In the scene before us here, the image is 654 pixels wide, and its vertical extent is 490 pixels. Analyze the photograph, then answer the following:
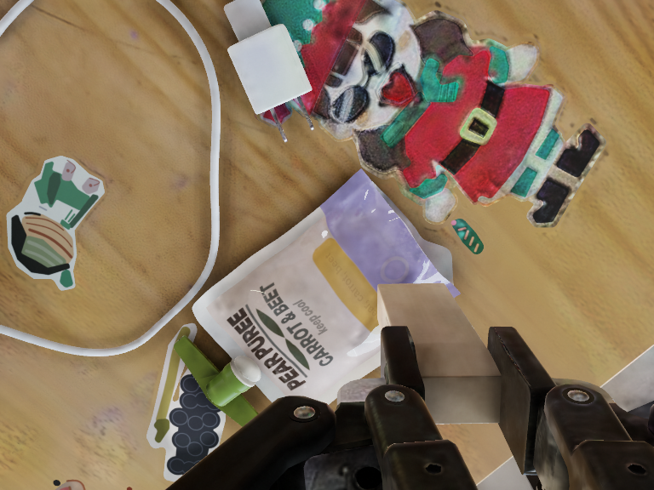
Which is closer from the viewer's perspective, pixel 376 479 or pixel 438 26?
pixel 376 479

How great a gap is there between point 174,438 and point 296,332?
98 mm

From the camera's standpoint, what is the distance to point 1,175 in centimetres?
28.7

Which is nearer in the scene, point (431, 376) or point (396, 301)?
point (431, 376)

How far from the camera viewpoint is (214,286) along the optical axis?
29.0 centimetres

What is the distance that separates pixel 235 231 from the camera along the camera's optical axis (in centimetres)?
29.4

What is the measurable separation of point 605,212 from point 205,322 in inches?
7.83

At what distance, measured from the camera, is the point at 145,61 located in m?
0.273

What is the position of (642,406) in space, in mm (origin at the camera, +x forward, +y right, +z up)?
(957, 497, -254)

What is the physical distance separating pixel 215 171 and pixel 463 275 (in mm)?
130

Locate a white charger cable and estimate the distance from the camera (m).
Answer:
[172, 8], 0.254 m

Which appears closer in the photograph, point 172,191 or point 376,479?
point 376,479

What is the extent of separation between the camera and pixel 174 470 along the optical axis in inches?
12.92

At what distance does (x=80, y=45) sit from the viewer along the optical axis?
272 millimetres

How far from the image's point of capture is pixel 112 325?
1.006ft

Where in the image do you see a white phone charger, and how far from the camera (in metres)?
(271, 85), 0.250 metres

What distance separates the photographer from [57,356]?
0.311 meters

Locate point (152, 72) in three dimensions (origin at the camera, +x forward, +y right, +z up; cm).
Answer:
(27.5, -7.9, 7.8)

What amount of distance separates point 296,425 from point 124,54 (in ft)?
0.710
